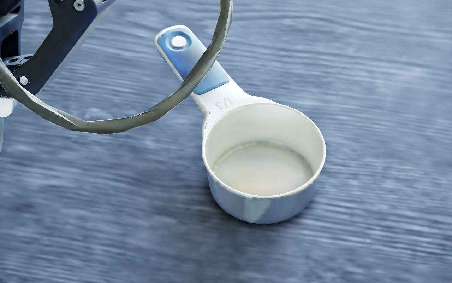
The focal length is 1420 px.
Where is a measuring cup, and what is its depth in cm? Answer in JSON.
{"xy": [254, 158], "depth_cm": 78.4}
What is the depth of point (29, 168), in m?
0.78
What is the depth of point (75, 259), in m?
0.74
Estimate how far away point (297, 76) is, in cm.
82.5
